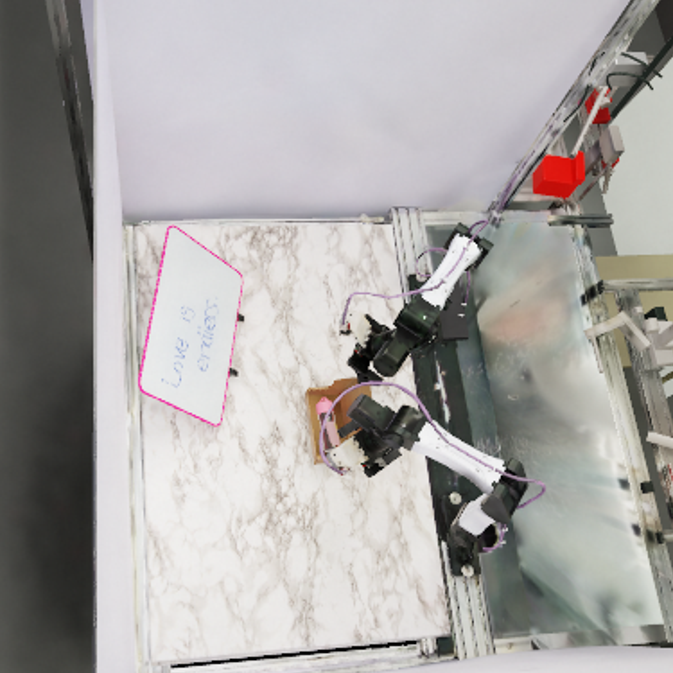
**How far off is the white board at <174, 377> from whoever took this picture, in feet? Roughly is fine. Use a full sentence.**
The camera sees the white board at <174, 377> at a depth of 6 feet.

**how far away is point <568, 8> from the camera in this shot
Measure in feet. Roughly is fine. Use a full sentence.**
The camera is separated from point <568, 8> by 6 feet.

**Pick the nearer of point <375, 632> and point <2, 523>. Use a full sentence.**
In the comparison between point <375, 632> and point <2, 523>, the closer to the camera is point <375, 632>.

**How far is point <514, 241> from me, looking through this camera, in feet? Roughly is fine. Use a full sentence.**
From the viewpoint of this photo, point <514, 241> is 8 feet away.

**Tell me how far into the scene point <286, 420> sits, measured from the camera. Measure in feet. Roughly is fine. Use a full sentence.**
In camera coordinates, point <286, 420> has a depth of 7 feet.

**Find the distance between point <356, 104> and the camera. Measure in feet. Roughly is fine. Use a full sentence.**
The depth of point <356, 104> is 6 feet.

